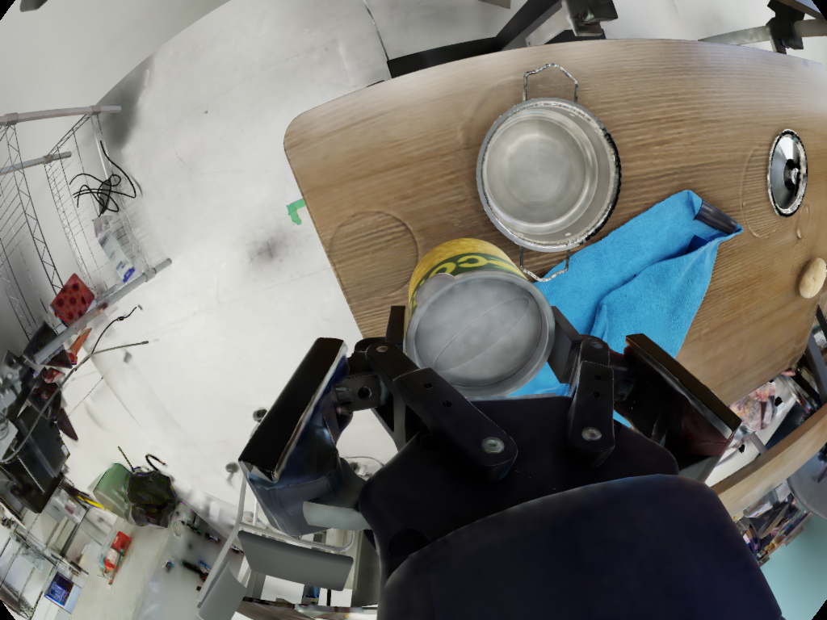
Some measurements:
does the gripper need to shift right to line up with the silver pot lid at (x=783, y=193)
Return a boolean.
True
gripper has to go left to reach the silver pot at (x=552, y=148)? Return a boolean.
False
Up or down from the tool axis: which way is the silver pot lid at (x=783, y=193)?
It's up.
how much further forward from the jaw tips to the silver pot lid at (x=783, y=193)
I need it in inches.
Roughly 3 in.
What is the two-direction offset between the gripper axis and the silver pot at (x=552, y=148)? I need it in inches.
Move 3 in right and 3 in up.
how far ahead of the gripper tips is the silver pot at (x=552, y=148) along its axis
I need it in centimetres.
Around 8 cm to go.
